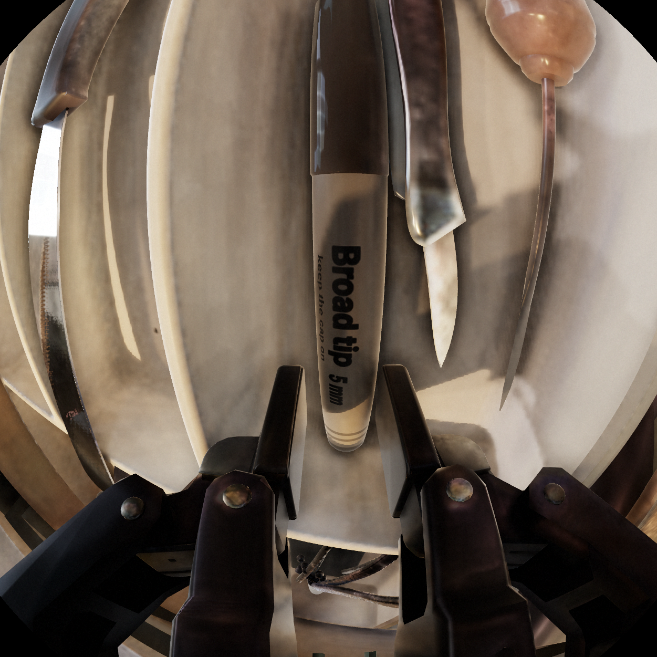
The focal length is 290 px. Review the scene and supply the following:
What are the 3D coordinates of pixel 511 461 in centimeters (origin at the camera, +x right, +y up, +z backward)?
(6.1, -4.4, -7.6)

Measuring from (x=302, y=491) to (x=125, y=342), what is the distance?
0.337 feet

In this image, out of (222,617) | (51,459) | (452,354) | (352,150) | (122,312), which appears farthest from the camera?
(51,459)

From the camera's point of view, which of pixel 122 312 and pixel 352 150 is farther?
pixel 122 312

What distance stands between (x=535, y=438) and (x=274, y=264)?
0.092 meters

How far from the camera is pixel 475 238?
2.77 inches

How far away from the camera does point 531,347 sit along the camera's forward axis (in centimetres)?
7.6

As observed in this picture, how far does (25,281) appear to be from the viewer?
0.066 meters

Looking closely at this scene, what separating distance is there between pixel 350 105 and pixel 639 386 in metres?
0.083

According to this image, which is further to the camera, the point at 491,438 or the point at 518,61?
the point at 491,438

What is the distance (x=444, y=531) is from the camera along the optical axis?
0.109 ft

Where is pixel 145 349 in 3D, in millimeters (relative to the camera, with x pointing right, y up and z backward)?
(-81, -9, -112)

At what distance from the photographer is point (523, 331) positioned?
7.2cm

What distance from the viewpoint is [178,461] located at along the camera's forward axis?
8.8 cm

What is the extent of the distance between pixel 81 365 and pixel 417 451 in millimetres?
137

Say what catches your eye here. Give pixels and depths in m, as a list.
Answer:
- kitchen utensil (410, 59): 0.042 m
- marker pen (341, 257): 0.064 m

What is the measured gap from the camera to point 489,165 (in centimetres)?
6.1

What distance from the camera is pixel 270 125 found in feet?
0.184
